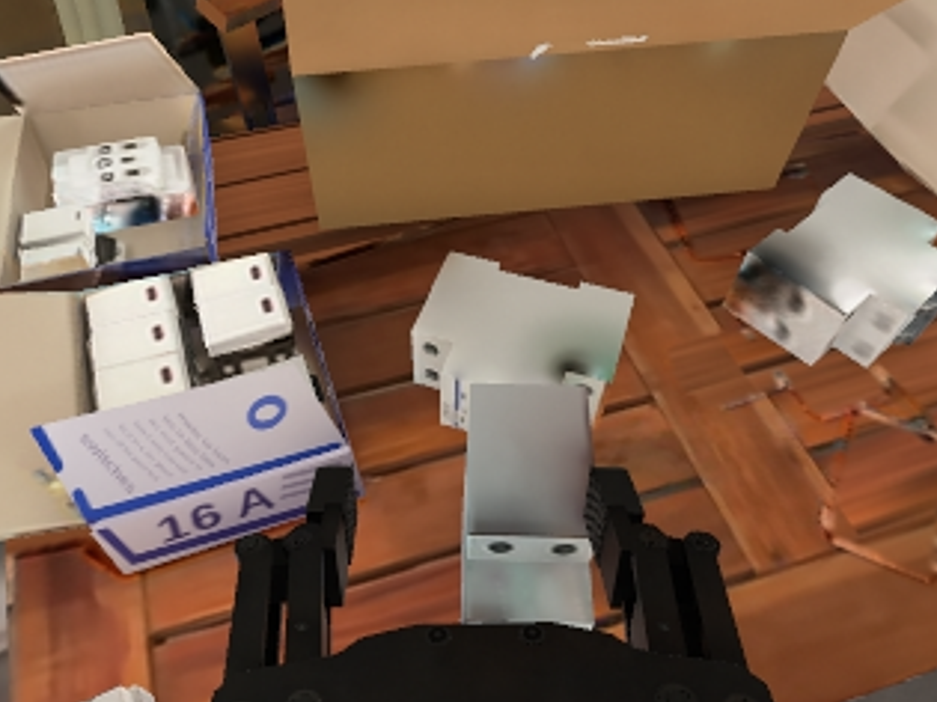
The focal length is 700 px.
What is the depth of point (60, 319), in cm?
31.6
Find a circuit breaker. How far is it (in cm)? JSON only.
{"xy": [831, 290], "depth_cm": 33.1}
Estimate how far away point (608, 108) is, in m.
0.37
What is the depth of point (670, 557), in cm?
14.8
